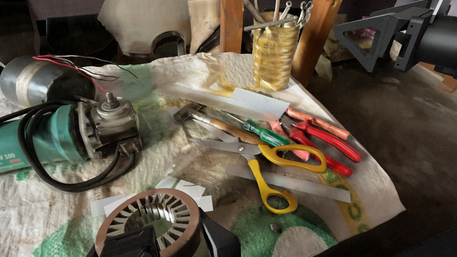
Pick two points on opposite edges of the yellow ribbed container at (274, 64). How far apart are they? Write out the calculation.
True span ≈ 13.8 cm
Edges: (273, 92), (276, 27)
Apparent span = √((276 - 273)² + (92 - 27)²) = 65 px
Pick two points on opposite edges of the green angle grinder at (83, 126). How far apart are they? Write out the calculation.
True span ≈ 8.7 cm
Edges: (77, 103), (94, 160)
Apparent span = √((94 - 77)² + (160 - 103)²) = 59 px
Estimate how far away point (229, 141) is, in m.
0.412
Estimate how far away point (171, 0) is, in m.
0.735
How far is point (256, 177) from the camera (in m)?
0.365
